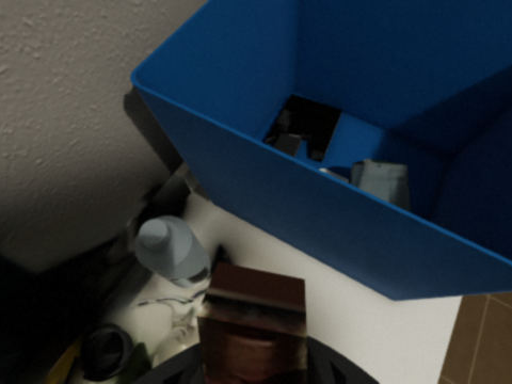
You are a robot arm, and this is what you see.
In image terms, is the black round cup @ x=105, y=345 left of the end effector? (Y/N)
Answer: Y
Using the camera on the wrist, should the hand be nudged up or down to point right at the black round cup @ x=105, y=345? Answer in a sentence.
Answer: Shift down, then it points at the black round cup @ x=105, y=345.
